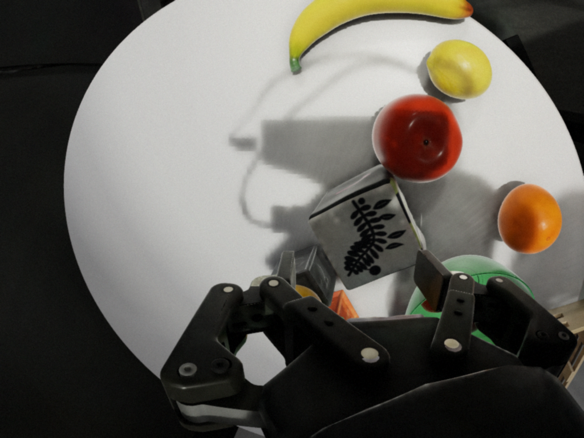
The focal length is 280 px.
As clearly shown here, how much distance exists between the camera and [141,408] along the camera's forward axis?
71.1cm

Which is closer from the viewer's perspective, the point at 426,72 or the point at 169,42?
the point at 426,72

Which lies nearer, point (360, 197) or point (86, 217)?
point (360, 197)

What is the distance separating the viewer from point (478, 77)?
166mm

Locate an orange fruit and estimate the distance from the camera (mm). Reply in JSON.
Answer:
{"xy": [532, 211], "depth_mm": 185}

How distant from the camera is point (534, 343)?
0.205ft

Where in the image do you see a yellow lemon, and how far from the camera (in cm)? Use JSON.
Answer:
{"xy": [468, 68], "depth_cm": 16.4}

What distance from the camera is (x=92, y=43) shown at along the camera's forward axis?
2.235 feet

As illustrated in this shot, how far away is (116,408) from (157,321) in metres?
0.495

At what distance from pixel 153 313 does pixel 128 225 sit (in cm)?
20.2

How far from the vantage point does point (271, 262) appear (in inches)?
14.07

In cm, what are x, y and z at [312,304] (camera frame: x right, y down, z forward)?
(0.7, 2.9, 9.2)

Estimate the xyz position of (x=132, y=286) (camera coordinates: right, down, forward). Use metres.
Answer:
(-0.317, 0.134, 0.483)

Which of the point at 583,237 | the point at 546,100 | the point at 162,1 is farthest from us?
the point at 162,1

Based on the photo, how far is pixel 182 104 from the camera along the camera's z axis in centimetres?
29.8

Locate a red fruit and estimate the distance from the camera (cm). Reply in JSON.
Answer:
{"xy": [413, 124], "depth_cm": 17.9}

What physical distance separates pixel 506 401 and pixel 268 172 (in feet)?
0.973

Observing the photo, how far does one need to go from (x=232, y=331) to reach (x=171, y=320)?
1.497ft

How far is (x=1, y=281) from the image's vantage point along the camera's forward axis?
410mm

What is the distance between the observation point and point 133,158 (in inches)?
13.82
